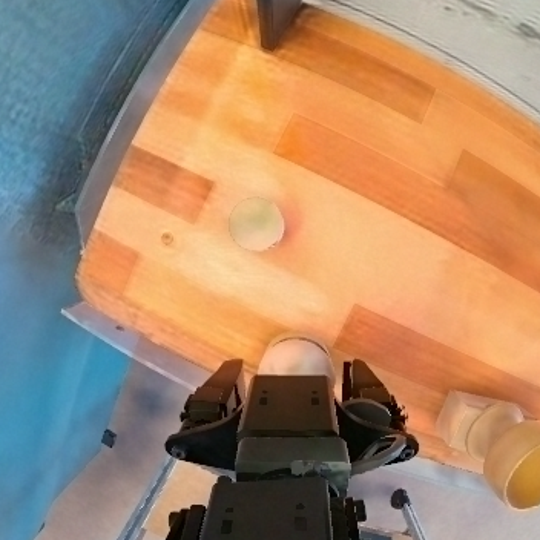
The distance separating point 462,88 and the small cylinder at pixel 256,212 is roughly 162 millimeters.
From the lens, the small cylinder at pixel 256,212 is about 193 millimeters away.
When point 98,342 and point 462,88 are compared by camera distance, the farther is point 98,342.
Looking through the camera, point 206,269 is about 227 millimeters away.
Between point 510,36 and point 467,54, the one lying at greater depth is point 467,54.
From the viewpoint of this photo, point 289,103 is 216 millimeters away.
